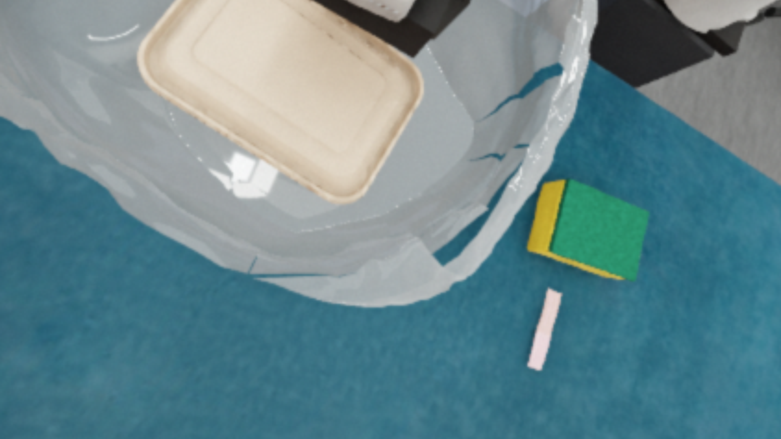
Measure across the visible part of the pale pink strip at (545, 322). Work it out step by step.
Physical size ≈ 7.6 cm
Edge pixels: (534, 368), (554, 291)
Size in the image = √((554 − 534)² + (368 − 291)²) = 80 px
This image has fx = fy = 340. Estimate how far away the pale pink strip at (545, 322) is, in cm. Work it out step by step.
Depth = focal length × physical size ÷ size in the image = 340 × 7.6 ÷ 80 = 32.3 cm
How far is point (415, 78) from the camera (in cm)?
26.9
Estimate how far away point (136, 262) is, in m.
0.25
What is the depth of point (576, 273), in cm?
34.6
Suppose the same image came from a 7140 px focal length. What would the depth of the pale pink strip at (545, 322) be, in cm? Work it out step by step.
Depth = focal length × physical size ÷ size in the image = 7140 × 7.6 ÷ 80 = 678.3 cm
